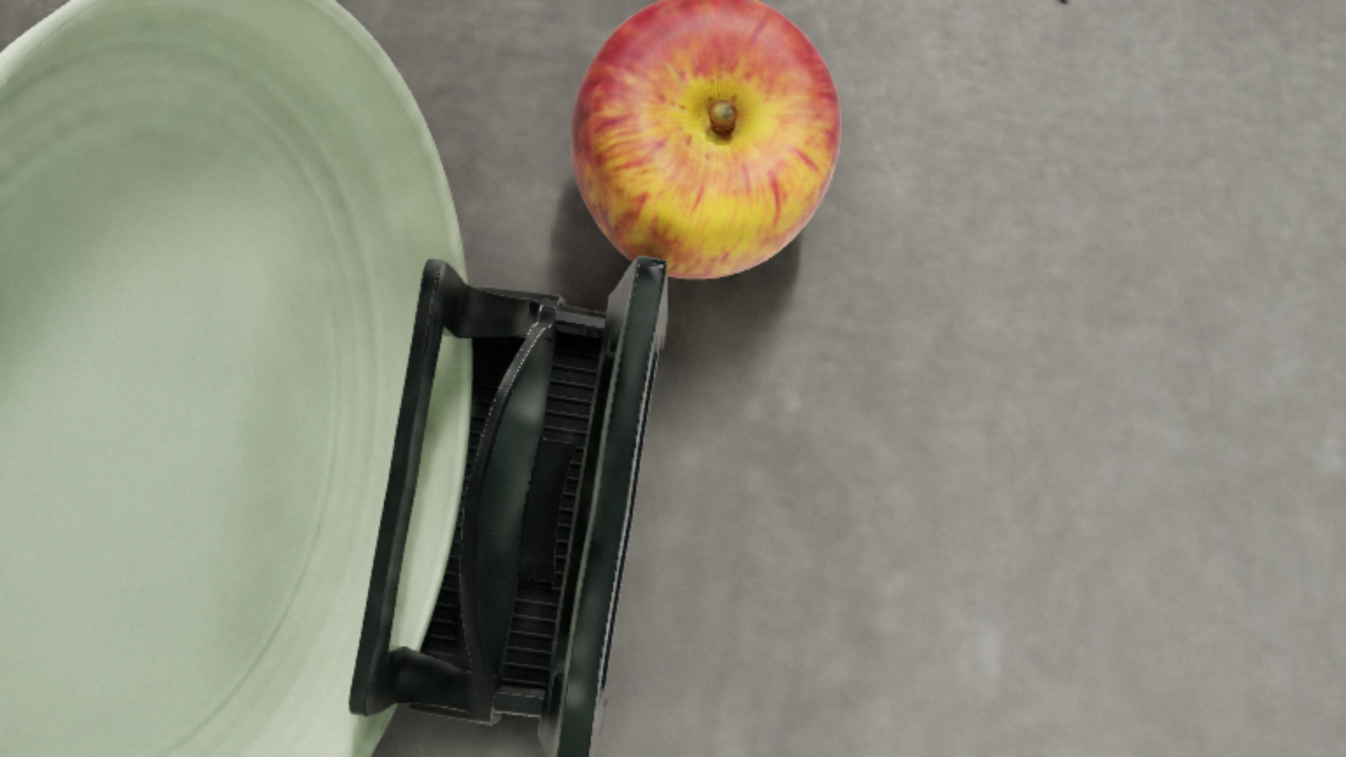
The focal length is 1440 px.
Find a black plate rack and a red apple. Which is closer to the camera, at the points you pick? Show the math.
Black plate rack: at (558, 396), depth ~ 39.2 cm
Red apple: at (745, 149), depth ~ 35.0 cm
Compare the depths: 35.0 < 39.2
Closer: red apple
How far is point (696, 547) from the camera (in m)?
0.398
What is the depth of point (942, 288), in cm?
40.8
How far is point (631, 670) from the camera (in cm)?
39.4
